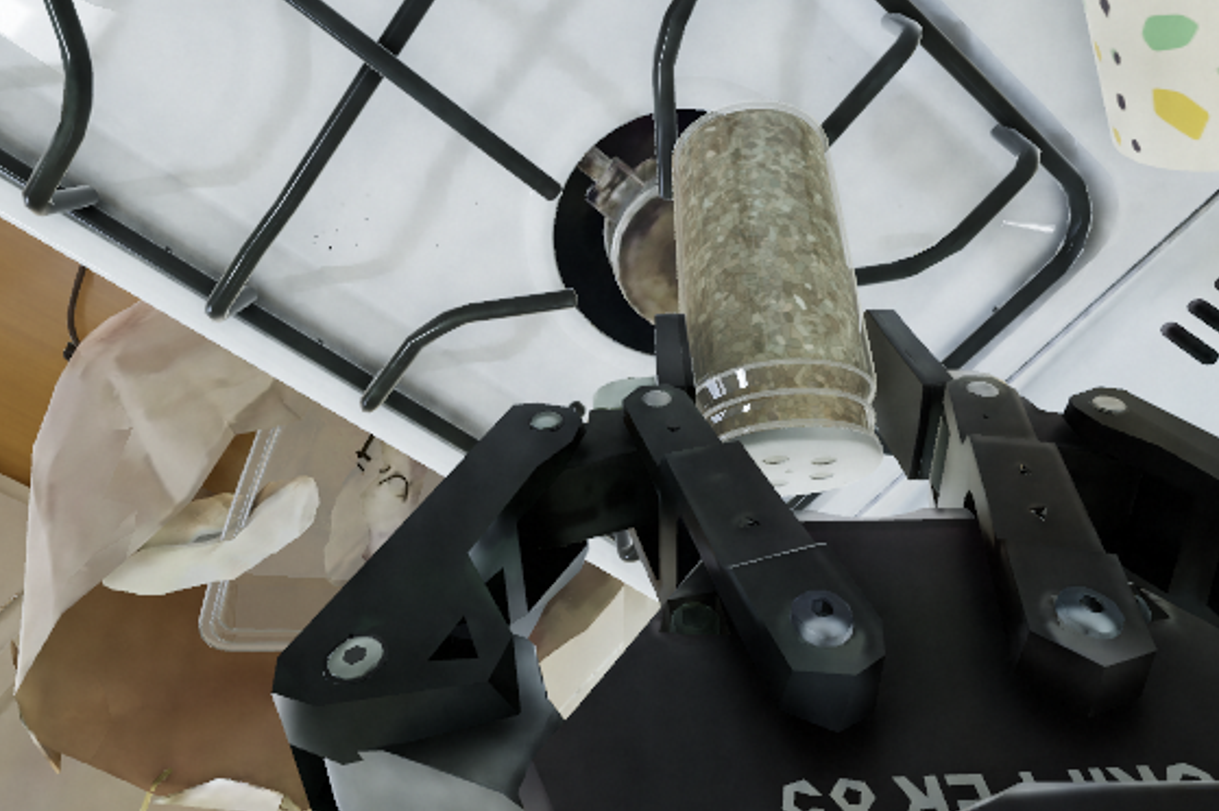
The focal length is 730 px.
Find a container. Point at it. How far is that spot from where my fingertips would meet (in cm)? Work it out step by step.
Where the fingertips would meet: at (771, 347), depth ≈ 17.2 cm
Container: at (733, 206), depth ≈ 16.4 cm
Ahead = object depth - fingertip depth = 16.4 - 17.2 = -0.8 cm
Right of the fingertips ≈ -0.9 cm
Down from the fingertips ≈ -3.2 cm
Total distance = sqrt(ahead^2 + right^2 + down^2) = sqrt((-0.8)^2 + (-0.9)^2 + (-3.2)^2) = 3.4 cm
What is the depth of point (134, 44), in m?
0.25
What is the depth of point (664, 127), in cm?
21.8
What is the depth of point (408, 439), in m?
0.29
